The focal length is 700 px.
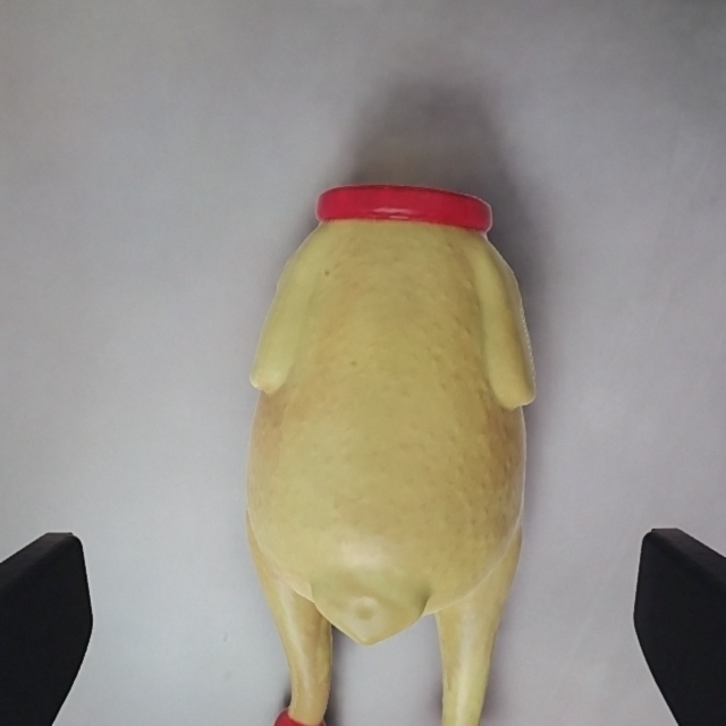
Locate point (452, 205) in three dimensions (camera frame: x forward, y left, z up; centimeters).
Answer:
(19.1, -2.4, 4.3)

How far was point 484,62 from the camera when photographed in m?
0.22

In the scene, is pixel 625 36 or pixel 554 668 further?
pixel 554 668

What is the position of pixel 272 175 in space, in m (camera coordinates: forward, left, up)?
(0.234, 0.030, 0.062)

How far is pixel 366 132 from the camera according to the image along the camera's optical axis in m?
0.23

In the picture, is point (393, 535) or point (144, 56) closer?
point (393, 535)

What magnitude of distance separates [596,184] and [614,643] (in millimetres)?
166

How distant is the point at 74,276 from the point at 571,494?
0.19 meters

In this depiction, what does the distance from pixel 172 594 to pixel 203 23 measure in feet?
0.66

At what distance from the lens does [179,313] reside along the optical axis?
24.4 cm

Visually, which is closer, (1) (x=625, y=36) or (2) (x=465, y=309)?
(2) (x=465, y=309)

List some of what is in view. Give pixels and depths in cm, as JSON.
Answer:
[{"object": "yellow rubber chicken", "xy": [387, 406], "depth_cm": 18.0}]

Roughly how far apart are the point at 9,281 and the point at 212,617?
143 mm

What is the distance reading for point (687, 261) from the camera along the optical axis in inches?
9.16

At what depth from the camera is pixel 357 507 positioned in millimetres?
178

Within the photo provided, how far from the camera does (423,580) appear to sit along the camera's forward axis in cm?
18.1

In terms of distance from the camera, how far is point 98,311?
0.25 m

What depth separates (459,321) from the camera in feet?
0.62
